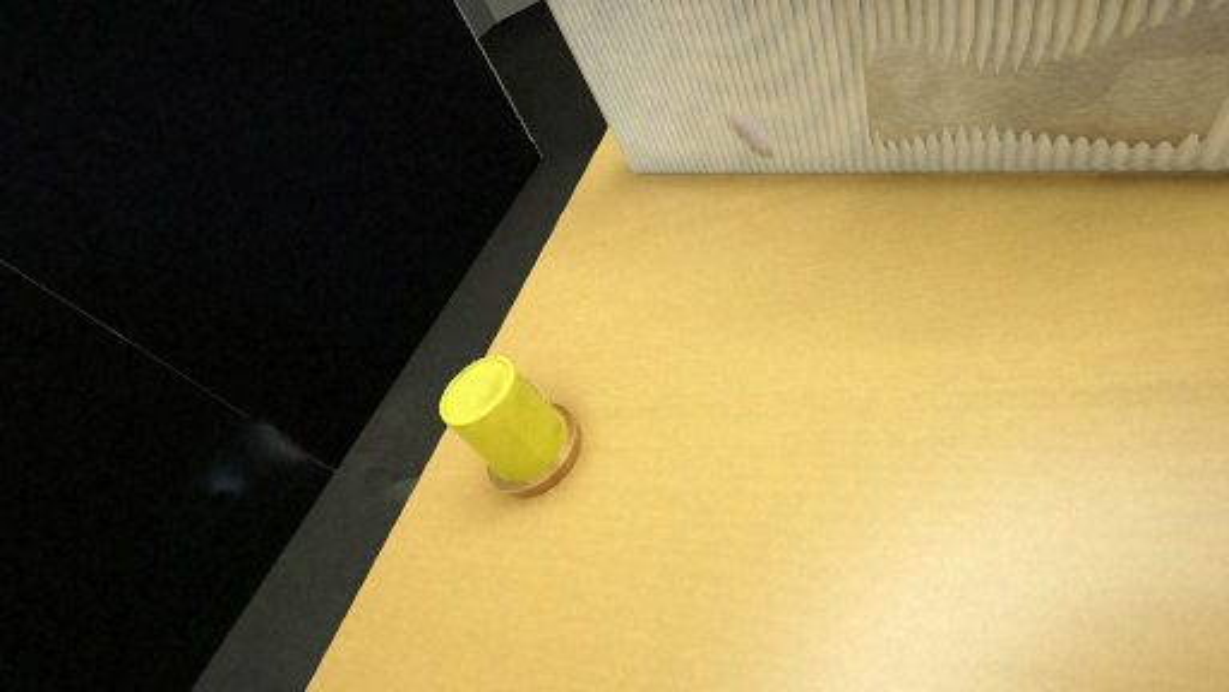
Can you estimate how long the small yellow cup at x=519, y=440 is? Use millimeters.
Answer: 70 mm
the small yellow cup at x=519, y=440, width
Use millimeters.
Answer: 39 mm
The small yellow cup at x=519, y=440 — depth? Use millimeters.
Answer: 217 mm
